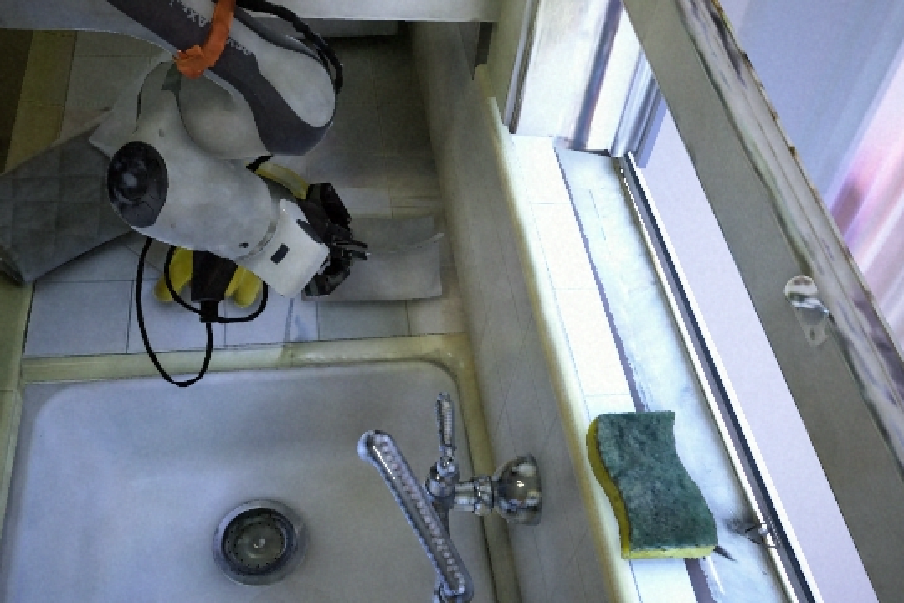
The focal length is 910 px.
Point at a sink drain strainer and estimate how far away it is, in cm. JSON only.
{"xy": [246, 538], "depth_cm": 112.8}
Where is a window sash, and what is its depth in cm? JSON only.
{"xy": [834, 337], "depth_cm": 48.1}
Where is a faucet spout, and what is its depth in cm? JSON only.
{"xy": [377, 454], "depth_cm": 78.2}
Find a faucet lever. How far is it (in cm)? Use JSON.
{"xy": [447, 438], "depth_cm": 80.8}
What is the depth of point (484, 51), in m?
1.005
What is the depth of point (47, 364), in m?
1.011
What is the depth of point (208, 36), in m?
0.694
